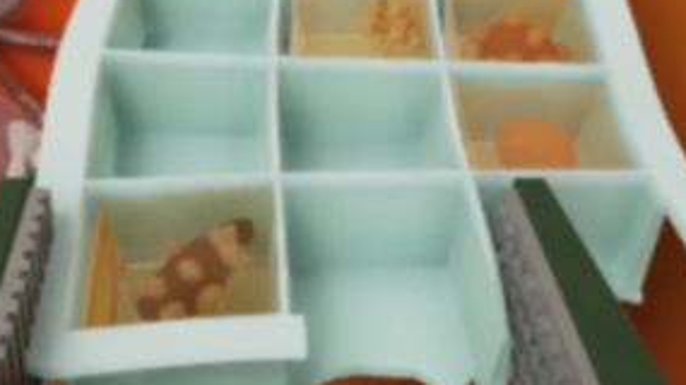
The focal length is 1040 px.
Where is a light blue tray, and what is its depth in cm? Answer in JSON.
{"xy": [398, 193], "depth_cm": 17.2}
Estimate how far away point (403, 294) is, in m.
0.174
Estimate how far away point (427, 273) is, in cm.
17.8
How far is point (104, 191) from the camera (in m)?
0.171
